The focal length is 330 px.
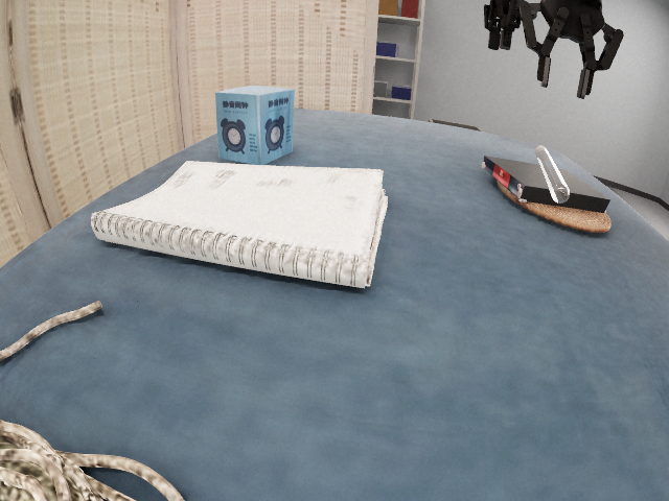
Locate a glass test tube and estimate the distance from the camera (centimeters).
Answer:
(549, 165), 30.7 centimeters

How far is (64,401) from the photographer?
0.102 metres

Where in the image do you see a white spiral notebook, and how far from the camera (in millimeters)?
[229, 230], 201 millimeters

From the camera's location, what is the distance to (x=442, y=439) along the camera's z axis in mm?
109

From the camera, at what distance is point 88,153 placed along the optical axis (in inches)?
16.00

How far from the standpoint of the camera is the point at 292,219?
9.01 inches

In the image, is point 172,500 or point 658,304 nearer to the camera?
point 172,500

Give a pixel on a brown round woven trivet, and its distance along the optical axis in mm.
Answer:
(576, 218), 281 mm

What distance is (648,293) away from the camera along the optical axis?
7.39 inches

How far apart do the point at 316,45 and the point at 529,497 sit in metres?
0.834

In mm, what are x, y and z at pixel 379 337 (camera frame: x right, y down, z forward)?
(22, 43, 156)

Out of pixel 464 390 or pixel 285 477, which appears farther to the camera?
pixel 464 390

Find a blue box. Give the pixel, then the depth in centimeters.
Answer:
[263, 111], 32.9 centimeters

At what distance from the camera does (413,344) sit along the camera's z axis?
15.2cm

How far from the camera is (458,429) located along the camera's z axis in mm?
113

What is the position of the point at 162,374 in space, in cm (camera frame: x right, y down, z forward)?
(-7.8, 5.6, 12.7)

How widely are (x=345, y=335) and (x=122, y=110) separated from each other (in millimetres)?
600

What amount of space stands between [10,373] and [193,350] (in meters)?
0.113

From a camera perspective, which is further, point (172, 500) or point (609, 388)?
point (609, 388)

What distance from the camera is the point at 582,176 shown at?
1.547 feet

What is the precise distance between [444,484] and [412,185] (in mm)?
289
